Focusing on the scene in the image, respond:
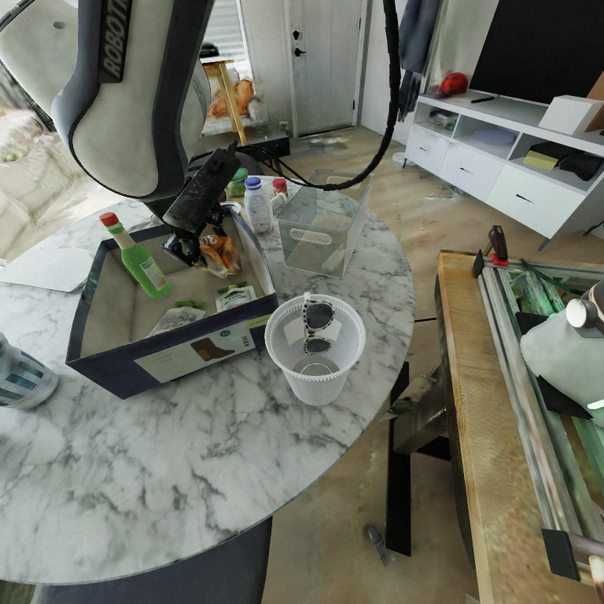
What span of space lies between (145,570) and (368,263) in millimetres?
585

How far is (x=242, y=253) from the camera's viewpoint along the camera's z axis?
2.006 feet

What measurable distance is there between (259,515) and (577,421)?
0.453 metres

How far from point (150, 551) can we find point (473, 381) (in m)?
0.497

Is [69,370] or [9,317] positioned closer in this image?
[69,370]

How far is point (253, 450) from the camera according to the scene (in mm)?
332

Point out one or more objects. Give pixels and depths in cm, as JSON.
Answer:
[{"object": "flat white slab", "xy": [37, 267], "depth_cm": 61.5}, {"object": "green bottle", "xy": [146, 273], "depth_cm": 47.5}, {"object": "clear case", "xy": [324, 233], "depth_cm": 46.0}, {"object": "orange snack bag", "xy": [220, 247], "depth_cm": 50.5}, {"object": "sunglasses", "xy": [322, 318], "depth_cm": 32.4}]

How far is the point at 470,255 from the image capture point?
0.597 metres

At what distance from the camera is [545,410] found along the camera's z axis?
1.102 ft

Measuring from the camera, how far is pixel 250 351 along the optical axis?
1.415 feet

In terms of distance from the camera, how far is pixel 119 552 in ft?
0.900

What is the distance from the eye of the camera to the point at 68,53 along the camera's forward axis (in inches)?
8.74

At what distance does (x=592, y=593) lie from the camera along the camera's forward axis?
9.93 inches

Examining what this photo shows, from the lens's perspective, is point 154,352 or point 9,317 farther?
point 9,317

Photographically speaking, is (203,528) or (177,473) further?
(177,473)

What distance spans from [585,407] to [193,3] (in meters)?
0.571

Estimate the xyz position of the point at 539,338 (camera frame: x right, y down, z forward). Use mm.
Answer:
(360, 55, 365)

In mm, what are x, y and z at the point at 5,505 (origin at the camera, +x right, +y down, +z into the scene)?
(-380, 260, 309)
